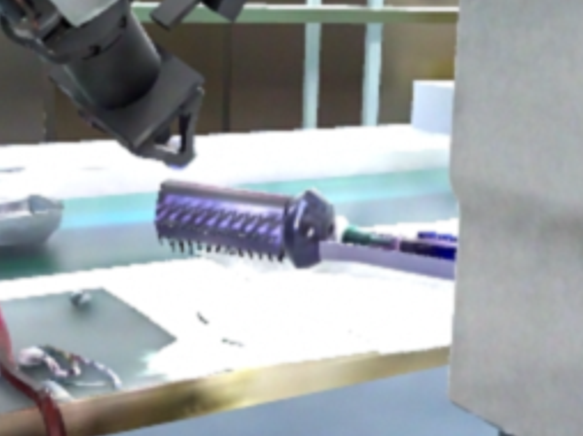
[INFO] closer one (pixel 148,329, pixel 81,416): pixel 81,416
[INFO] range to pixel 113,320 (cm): 73.9
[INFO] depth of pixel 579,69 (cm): 45.0
